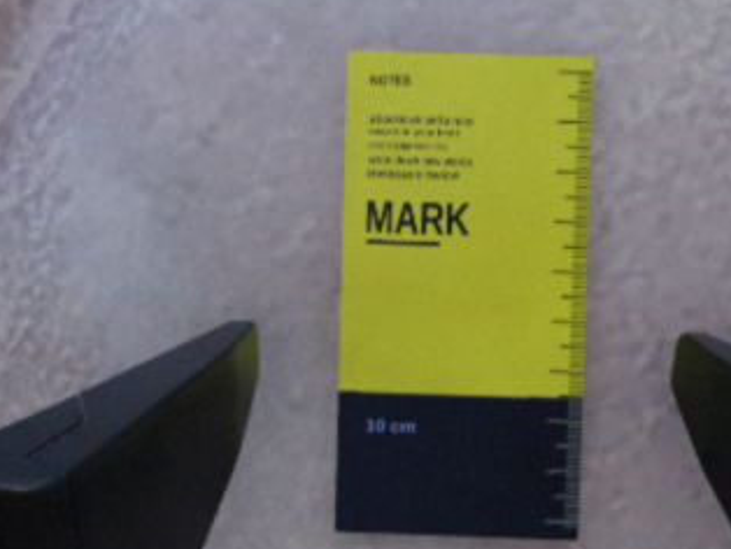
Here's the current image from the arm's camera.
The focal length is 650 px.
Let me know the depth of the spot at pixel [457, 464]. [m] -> 0.137 m.
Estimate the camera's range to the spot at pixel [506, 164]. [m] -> 0.129 m.
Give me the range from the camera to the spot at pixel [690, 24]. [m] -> 0.125 m.
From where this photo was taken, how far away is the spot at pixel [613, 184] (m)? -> 0.130 m.
